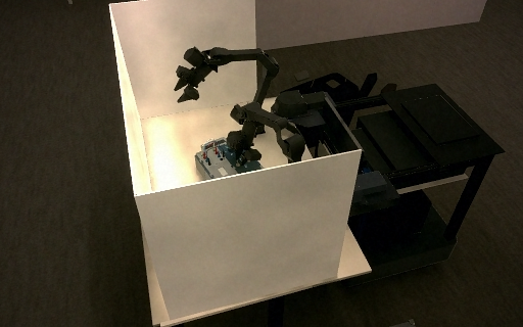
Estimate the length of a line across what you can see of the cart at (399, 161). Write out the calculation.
Actual span: about 97.1 cm
Opposite edges: (373, 96), (440, 261)
Apparent span = sqrt((440 - 373)^2 + (261 - 96)^2) = 178 px
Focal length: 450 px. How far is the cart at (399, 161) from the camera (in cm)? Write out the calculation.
Depth = focal length * actual span / apparent span = 450 * 97.1 / 178 = 245.5 cm
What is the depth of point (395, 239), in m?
2.358
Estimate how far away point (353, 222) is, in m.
2.070
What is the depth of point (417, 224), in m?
2.313
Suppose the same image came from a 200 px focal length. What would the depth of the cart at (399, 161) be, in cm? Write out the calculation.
Depth = focal length * actual span / apparent span = 200 * 97.1 / 178 = 109.1 cm
